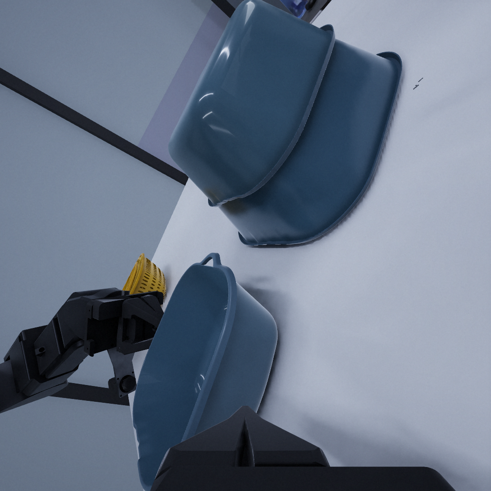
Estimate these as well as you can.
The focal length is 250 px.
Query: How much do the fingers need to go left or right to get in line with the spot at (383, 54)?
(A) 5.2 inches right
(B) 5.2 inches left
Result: (A)
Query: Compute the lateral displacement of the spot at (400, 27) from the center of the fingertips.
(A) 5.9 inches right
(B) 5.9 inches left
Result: (A)
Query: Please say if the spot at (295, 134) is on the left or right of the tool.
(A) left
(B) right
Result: (B)
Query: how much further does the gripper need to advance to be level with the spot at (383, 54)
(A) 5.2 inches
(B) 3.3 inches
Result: (B)
